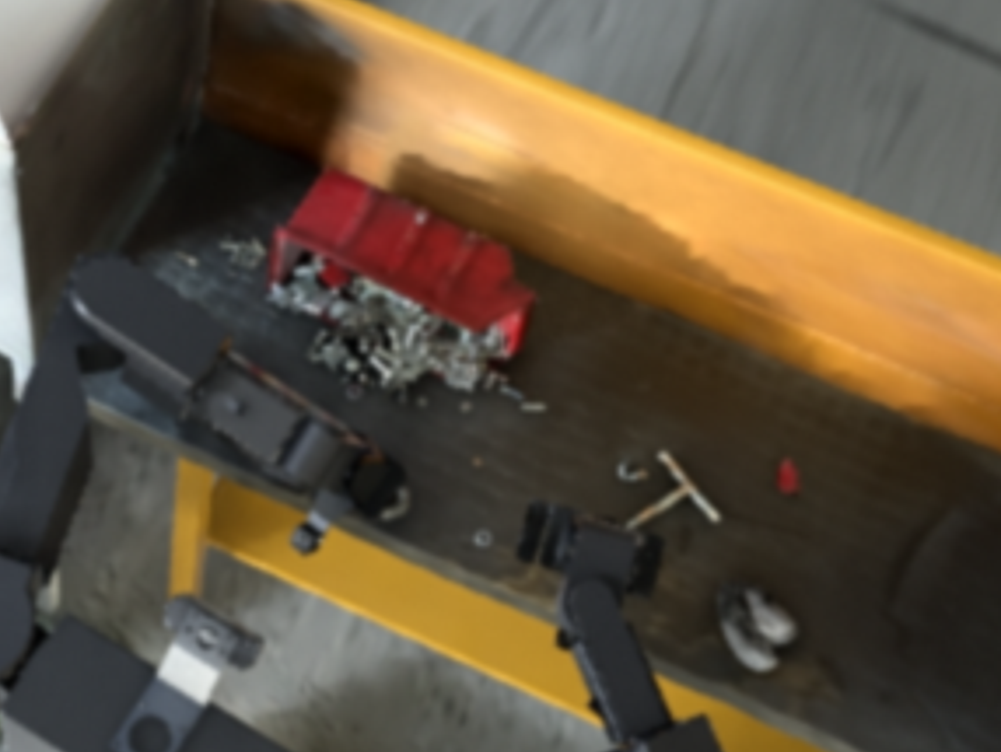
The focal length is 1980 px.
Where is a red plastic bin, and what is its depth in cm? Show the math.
Pixel: (362, 211)
Endpoints: (291, 223), (534, 314)
Span in pixels = √((534 - 291)² + (314 - 223)²) = 259 px
Physical span ≈ 30.2 cm
Depth = focal length × physical span / span in pixels = 1980 × 30.2 / 259 = 230.9 cm
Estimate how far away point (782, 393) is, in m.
2.384
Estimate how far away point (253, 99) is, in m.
2.478
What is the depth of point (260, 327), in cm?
238.5
